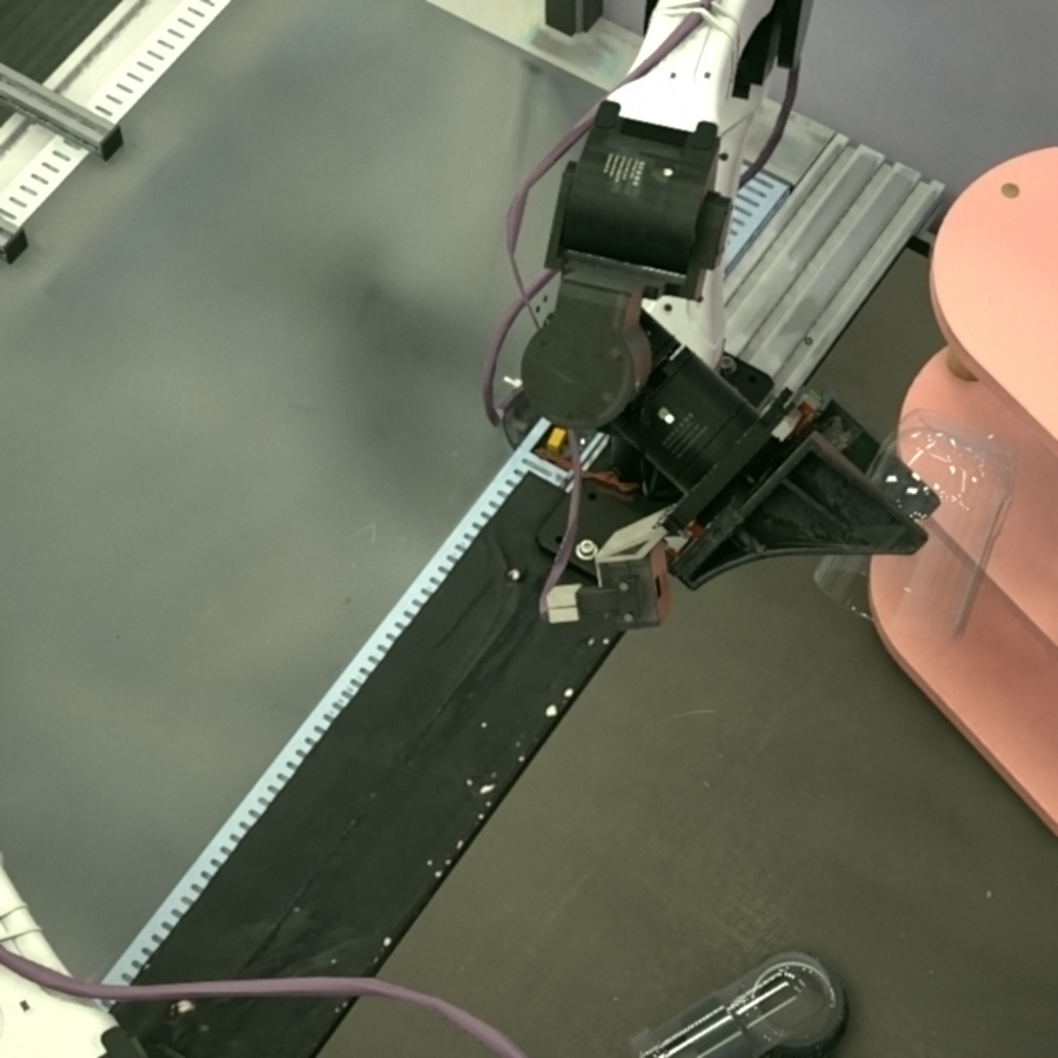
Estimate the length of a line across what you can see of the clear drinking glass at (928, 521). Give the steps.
Physical size ≈ 12.0 cm
Opposite edges: (877, 625), (977, 425)
Apparent size = sqrt((977 - 877)^2 + (625 - 425)^2) = 224 px
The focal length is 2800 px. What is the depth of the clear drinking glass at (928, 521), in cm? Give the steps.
Depth = focal length * physical size / apparent size = 2800 * 12.0 / 224 = 150.0 cm
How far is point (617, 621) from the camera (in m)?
1.483
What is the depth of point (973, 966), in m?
1.701
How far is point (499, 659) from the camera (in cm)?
181.0
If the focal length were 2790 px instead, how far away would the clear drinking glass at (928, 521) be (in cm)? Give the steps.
Depth = focal length * physical size / apparent size = 2790 * 12.0 / 224 = 149.5 cm
